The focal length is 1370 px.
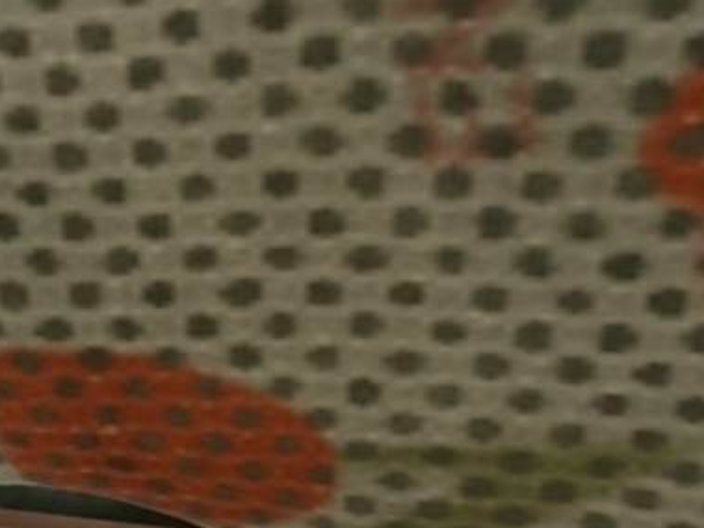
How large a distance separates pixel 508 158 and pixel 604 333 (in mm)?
12

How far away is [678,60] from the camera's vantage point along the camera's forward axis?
2.74 inches

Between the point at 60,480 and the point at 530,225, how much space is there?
0.041 meters

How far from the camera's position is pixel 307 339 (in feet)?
0.272

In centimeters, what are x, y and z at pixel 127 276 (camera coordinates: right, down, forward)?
(-1.4, 0.1, 8.2)

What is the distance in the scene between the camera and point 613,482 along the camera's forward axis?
0.277 ft

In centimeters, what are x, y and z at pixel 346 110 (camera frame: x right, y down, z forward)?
(0.0, -0.8, 7.4)

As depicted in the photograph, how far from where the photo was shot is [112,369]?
0.087 m

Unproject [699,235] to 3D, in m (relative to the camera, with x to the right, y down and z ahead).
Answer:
(0.018, -0.002, 0.074)

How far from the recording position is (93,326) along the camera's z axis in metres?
0.085

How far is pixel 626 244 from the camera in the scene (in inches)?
2.96

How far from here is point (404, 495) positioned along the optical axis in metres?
0.089

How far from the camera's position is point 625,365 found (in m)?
0.079

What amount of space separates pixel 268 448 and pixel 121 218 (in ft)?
0.063

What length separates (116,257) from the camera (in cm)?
8.2
